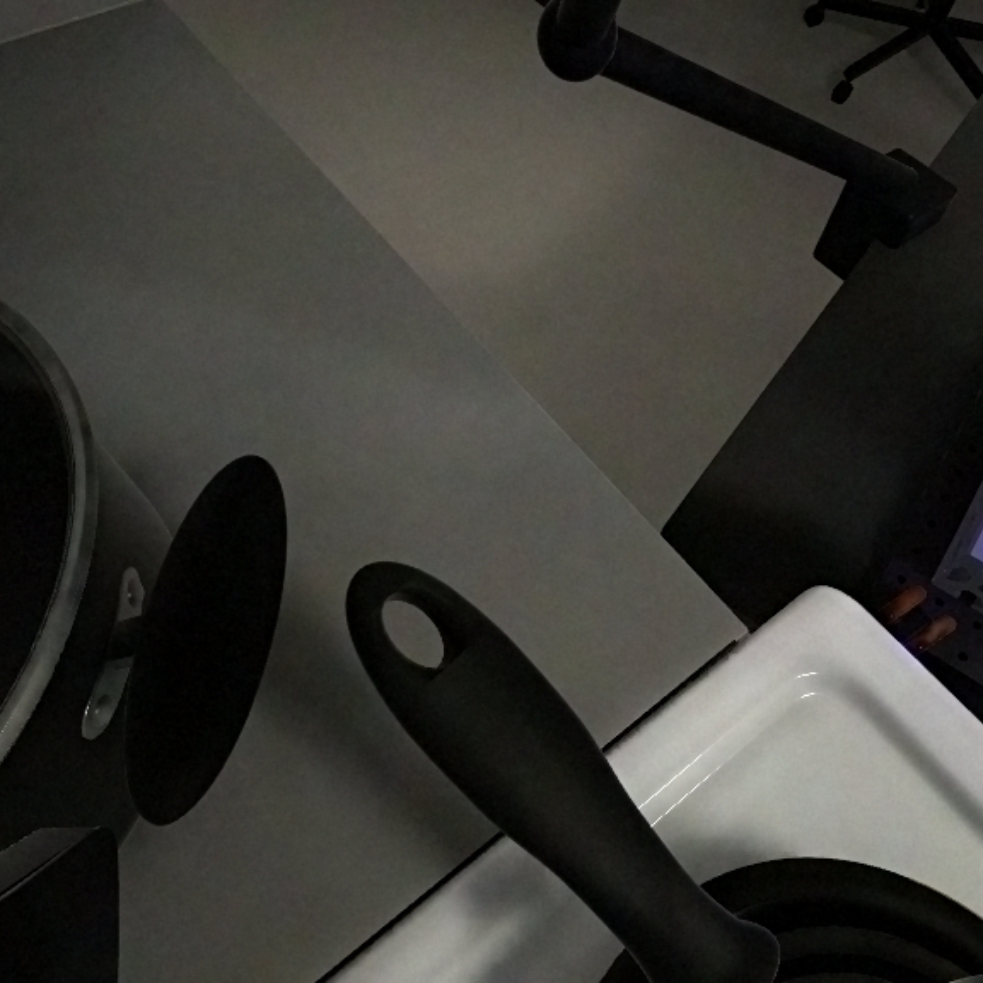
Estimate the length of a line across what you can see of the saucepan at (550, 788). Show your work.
True span ~ 3.0 cm
Edge pixels: (503, 832), (598, 746)
Apparent span = sqrt((598 - 503)**2 + (832 - 746)**2) = 128 px
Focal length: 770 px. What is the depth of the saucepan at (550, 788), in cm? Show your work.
Depth = focal length * true span / apparent span = 770 * 3.0 / 128 = 18.0 cm
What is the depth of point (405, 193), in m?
1.784
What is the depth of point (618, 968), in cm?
24.6
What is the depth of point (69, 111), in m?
0.448
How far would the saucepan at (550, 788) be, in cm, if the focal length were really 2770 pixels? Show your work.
Depth = focal length * true span / apparent span = 2770 * 3.0 / 128 = 64.9 cm
